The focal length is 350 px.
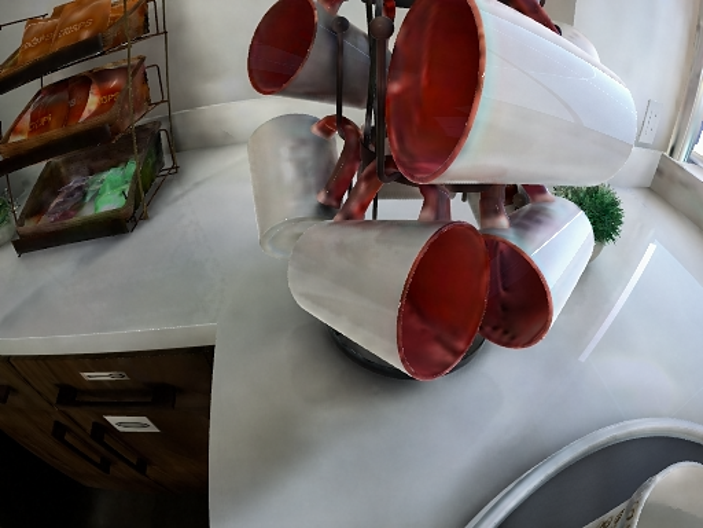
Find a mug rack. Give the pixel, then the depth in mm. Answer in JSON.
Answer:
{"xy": [378, 37], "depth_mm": 146}

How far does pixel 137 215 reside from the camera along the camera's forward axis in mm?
555

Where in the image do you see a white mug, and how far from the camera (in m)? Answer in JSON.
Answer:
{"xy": [434, 264], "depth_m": 0.234}

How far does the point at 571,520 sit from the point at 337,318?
0.240 meters

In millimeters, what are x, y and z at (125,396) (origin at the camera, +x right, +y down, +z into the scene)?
(-342, 201, 425)

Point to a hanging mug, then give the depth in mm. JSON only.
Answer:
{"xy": [295, 178], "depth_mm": 269}

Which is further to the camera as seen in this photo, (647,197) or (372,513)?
(647,197)

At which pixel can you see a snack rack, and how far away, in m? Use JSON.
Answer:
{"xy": [99, 136], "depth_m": 0.433}

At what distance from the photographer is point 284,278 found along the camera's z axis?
42.6 cm

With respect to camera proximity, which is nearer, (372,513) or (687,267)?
(372,513)

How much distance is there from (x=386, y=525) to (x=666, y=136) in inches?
41.78

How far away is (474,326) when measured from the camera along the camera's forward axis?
211 millimetres

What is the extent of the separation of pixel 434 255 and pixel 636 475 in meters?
0.271

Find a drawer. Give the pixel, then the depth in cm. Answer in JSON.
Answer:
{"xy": [100, 378], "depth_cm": 39.0}

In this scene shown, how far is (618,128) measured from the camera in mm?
120

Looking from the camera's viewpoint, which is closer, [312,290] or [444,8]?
[444,8]

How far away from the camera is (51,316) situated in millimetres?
359

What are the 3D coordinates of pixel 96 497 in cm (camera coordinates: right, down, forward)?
(-90.3, 82.5, 80.6)

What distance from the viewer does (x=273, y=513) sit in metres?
0.217

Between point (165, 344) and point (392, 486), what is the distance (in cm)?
30.3

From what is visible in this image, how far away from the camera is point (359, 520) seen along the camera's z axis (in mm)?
215

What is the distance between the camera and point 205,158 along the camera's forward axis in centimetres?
74.1
